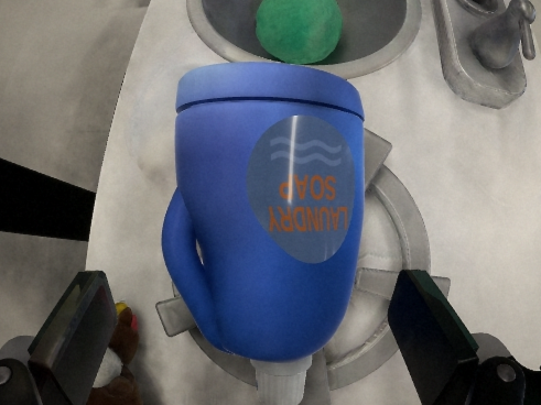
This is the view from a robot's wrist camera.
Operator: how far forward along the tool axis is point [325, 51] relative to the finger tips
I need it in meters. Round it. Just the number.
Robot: 0.16
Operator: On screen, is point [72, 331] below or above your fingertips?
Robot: Below.
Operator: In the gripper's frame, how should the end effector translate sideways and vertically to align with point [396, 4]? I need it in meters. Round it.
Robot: right: 0.11, then up: 0.12
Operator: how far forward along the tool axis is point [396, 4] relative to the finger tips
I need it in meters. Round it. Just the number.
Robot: 0.16
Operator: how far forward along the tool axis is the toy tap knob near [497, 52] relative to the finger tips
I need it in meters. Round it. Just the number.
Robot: 0.07
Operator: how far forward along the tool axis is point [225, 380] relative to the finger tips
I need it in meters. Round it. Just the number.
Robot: 0.02
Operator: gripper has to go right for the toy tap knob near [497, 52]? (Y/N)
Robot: Y.
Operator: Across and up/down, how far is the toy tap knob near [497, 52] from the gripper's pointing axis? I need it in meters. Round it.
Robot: right: 0.14, then up: 0.09
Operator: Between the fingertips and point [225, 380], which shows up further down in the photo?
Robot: Point [225, 380].
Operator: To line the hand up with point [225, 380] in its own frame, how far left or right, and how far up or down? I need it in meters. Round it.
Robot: left: 0.01, then down: 0.09
